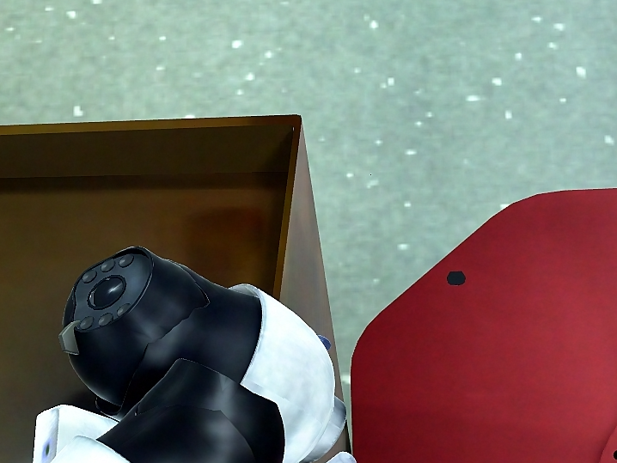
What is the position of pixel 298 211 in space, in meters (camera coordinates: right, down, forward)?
(-0.006, -0.012, 2.127)

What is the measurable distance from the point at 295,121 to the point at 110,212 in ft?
0.417

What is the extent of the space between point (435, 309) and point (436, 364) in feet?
0.155

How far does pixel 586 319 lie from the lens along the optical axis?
2427 mm

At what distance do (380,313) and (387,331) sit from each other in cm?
1.6

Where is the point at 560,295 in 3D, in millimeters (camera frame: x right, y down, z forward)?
(173, 44, 2440)

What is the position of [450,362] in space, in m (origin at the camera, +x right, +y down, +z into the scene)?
(0.096, 0.089, 2.408)

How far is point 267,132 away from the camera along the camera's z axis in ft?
7.056

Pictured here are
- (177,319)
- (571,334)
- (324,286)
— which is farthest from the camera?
(571,334)

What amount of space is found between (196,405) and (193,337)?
0.085 m

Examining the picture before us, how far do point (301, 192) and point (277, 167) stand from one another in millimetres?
47

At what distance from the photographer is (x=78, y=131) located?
2152 mm

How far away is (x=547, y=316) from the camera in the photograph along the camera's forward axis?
2.430 meters

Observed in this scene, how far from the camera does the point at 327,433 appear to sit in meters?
1.919

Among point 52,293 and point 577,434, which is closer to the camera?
point 52,293

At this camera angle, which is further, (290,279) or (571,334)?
(571,334)

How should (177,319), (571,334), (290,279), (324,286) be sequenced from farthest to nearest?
(571,334) > (324,286) > (290,279) > (177,319)

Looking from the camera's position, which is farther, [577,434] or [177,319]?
[577,434]

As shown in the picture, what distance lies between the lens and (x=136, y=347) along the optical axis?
1.849 metres

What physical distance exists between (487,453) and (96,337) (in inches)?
22.20

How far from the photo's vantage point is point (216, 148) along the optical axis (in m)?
2.163

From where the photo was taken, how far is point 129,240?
2.152m

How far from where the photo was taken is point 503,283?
2449 mm
